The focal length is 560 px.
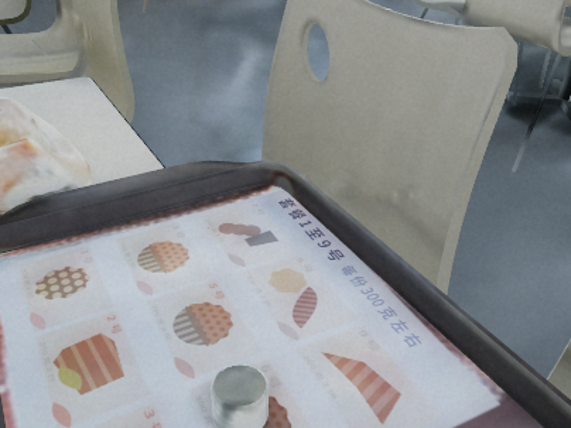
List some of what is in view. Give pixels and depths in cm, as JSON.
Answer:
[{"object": "white orange food wrapper", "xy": [48, 170], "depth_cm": 45.1}, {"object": "dark gray serving tray", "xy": [188, 180], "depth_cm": 48.6}]

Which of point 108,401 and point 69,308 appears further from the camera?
point 69,308

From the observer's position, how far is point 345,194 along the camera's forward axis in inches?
29.45

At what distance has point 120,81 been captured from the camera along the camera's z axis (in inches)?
53.68

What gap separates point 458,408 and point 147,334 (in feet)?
0.625

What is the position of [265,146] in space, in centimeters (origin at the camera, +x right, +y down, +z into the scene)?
(-3.4, -9.9, 85.4)

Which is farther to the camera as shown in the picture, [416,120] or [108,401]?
[416,120]

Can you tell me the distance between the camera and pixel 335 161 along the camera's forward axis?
749 mm

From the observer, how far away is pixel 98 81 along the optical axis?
1521 millimetres

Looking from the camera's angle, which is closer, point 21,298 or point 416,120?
point 21,298

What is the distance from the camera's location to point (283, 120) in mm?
806

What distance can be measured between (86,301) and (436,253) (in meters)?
0.380

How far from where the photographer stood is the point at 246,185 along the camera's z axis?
0.512 m

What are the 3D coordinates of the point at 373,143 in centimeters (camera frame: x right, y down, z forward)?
(10.2, -8.1, 68.3)

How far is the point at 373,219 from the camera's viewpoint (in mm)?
709

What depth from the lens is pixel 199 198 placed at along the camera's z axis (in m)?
0.492

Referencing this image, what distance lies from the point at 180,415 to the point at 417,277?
0.183m

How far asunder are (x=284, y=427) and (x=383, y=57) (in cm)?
47.5
